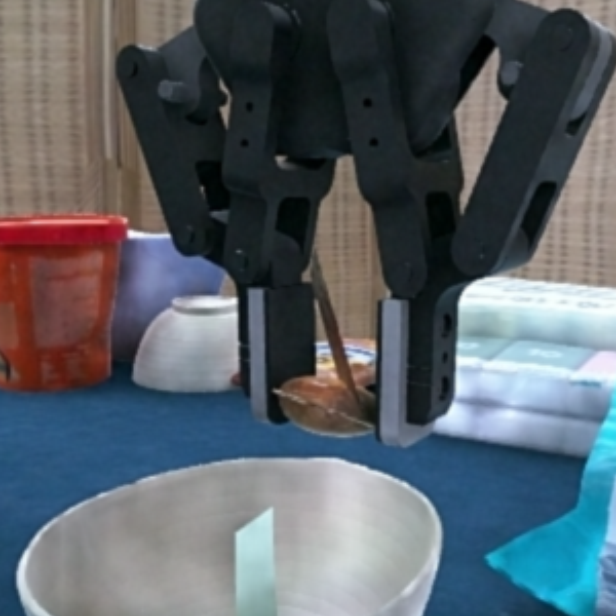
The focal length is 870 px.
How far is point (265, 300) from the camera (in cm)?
22.8
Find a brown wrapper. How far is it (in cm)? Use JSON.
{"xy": [345, 419], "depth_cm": 22.0}
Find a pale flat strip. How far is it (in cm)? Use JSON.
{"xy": [261, 594], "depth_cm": 25.7}
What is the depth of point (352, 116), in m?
0.200
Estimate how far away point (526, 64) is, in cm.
18.3
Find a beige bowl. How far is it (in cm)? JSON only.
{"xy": [358, 539], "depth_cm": 29.4}
